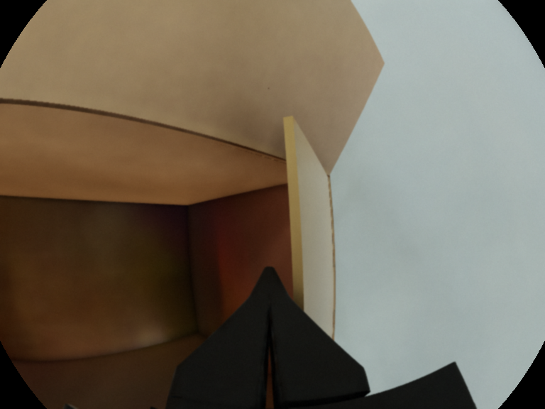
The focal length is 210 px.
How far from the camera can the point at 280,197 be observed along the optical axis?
0.266 m

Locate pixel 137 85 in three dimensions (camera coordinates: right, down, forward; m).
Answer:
(-0.061, -0.053, 0.070)

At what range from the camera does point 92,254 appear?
268 mm

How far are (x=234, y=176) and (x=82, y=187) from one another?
0.194 metres

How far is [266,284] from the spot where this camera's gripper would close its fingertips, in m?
0.026

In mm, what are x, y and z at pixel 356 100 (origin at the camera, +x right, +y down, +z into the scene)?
(85, -105, 182)

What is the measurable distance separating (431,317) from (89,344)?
63.5 centimetres

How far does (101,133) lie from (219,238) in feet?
0.938

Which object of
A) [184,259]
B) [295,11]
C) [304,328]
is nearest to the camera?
[304,328]

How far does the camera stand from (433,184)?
29.0 cm

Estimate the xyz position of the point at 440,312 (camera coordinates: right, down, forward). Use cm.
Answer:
(30.5, 19.5, 25.9)

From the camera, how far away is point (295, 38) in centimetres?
10.5

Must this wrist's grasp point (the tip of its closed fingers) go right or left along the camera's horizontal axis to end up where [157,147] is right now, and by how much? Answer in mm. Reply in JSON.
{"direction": "left", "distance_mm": 70}

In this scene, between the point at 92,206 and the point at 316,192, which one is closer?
the point at 316,192

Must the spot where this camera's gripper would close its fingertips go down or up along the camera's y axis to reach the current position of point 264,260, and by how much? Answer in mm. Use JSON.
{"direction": "down", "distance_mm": 39}

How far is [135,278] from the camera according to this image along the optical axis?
32.5 centimetres

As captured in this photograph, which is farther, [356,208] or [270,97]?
[356,208]

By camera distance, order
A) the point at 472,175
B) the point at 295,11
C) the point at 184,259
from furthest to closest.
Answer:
the point at 184,259, the point at 472,175, the point at 295,11

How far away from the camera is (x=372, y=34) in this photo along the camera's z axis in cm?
34.5

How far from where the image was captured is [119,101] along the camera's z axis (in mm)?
68

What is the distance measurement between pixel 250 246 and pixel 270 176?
0.126 m

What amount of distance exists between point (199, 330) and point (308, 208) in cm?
45.7

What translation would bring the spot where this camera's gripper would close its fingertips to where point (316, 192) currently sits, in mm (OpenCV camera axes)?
(30, -46, 26)

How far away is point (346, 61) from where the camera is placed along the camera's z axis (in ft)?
0.468

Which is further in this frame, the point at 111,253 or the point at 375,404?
the point at 111,253

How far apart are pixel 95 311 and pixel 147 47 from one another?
41.8cm

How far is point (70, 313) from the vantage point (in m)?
0.209
